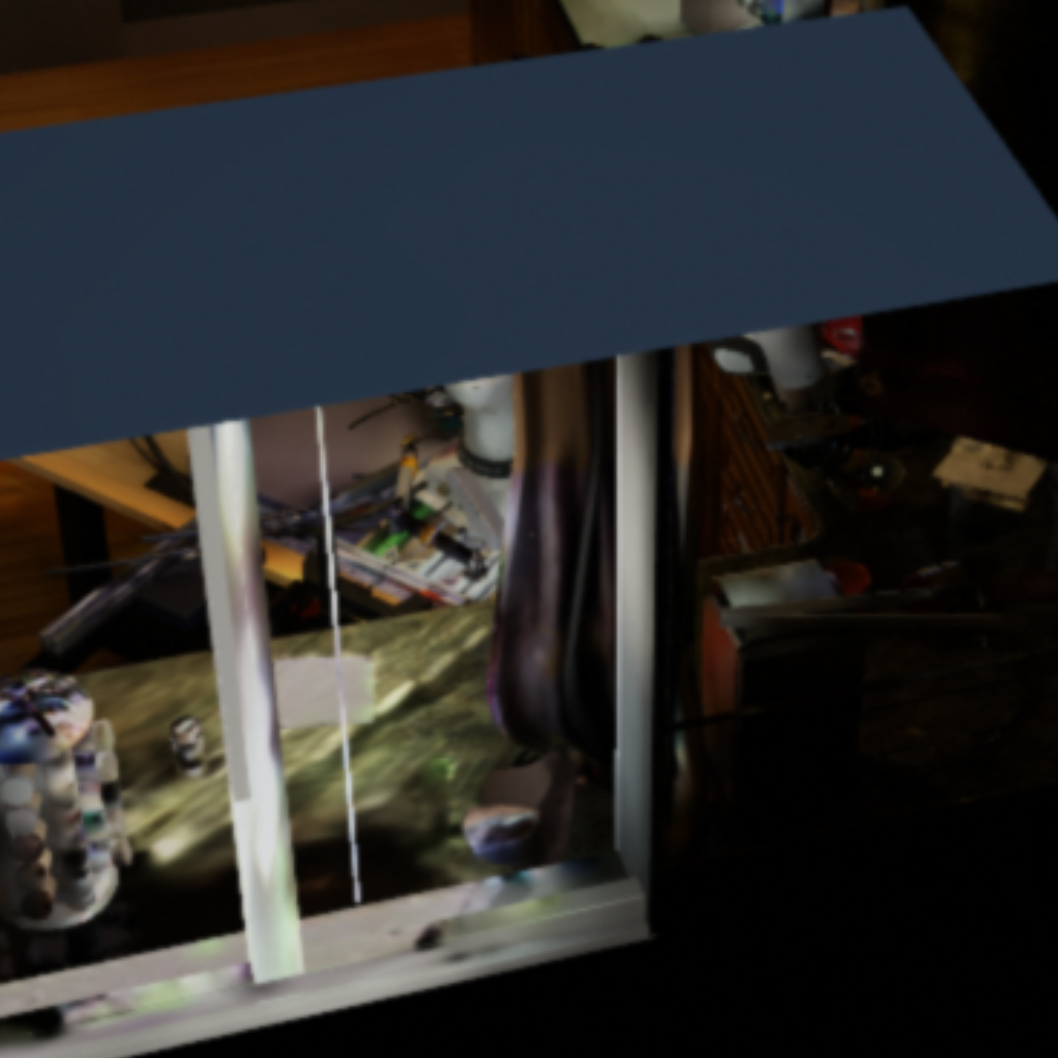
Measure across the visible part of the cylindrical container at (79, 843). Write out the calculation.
Real span ~ 37.9 cm
Edge pixels: (14, 672), (65, 927)
Apparent span = sqrt((65 - 14)**2 + (927 - 672)**2) = 260 px
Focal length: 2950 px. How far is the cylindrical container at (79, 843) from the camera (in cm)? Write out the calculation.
Depth = focal length * real span / apparent span = 2950 * 37.9 / 260 = 430.0 cm
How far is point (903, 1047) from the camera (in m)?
4.817
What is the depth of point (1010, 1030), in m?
4.880
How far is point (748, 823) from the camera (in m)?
4.346
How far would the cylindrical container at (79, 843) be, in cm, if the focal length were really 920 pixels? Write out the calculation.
Depth = focal length * real span / apparent span = 920 * 37.9 / 260 = 134.1 cm
